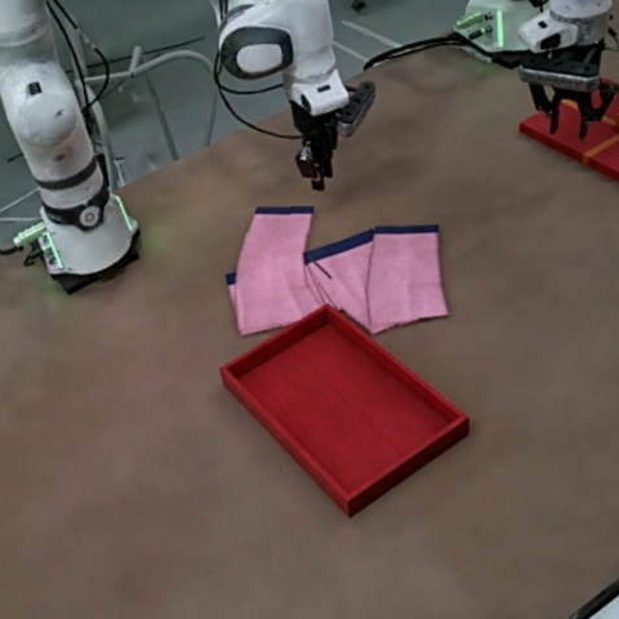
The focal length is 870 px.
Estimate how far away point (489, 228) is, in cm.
149.4
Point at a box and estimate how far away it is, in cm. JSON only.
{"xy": [370, 414], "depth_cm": 124.6}
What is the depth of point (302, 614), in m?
1.051
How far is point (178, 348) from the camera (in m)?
1.425
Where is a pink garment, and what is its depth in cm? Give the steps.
Position in the image: (377, 262)
Endpoints: (236, 270), (439, 268)
Span in pixels = sqrt((439 - 236)^2 + (270 - 268)^2) = 203 px
Actual span ≈ 34.6 cm
Distance from the camera = focal length * actual span / span in pixels = 870 * 34.6 / 203 = 148.3 cm
